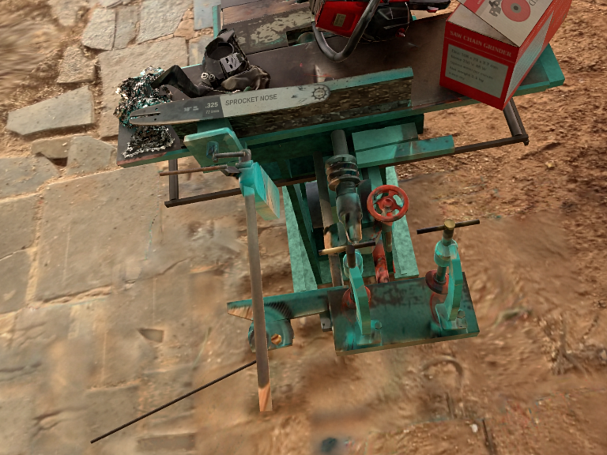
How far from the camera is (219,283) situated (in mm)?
2290

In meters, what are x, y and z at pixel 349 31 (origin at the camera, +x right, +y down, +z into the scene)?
(0.128, -0.542, 1.449)

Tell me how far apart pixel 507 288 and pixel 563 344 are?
0.282 metres

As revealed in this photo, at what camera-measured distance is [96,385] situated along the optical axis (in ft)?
7.129

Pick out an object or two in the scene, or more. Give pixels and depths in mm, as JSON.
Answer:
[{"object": "black machine cover", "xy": [224, 47], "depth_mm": 1613}, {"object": "grey chainsaw guide bar", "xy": [242, 103], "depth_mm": 1344}]

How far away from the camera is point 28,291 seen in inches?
95.31

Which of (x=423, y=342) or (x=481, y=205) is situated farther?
(x=481, y=205)

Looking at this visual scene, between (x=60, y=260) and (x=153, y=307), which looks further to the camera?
(x=60, y=260)

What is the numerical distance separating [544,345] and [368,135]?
1.128m

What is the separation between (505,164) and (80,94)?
2315 mm

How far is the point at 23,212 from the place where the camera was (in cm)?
262.6

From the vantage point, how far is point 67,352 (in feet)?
7.406

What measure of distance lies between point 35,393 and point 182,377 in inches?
25.52

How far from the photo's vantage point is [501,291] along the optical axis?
2.091 meters

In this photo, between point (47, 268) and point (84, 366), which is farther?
point (47, 268)

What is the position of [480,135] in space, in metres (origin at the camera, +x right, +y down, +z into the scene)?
(0.822, -0.428, 2.433)

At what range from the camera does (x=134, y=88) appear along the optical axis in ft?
5.307

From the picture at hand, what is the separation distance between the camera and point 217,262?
7.657ft
